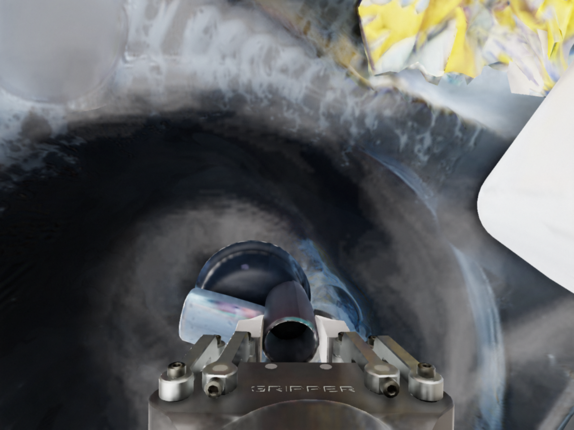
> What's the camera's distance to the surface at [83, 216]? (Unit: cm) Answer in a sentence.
The estimated depth of the surface at [83, 216] from the camera is 34.5cm.
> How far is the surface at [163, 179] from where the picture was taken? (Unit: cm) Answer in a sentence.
The estimated depth of the surface at [163, 179] from the camera is 35.4cm.
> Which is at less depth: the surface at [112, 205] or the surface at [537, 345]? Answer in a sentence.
Depth-wise, of the surface at [112, 205] and the surface at [537, 345], the nearer is the surface at [537, 345].
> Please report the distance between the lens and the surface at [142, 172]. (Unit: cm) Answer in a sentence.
From where the picture was taken, the surface at [142, 172] is about 32.6cm away.
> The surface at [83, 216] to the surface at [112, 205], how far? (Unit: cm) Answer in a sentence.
The 3D distance between the surface at [83, 216] and the surface at [112, 205] comes to 2.8cm.
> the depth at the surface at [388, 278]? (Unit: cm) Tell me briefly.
The depth of the surface at [388, 278] is 31.9cm.
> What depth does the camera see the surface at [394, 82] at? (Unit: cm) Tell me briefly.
The depth at the surface at [394, 82] is 26.2cm.
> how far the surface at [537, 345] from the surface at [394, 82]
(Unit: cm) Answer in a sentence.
The 3D distance between the surface at [537, 345] and the surface at [394, 82] comes to 22.0cm.
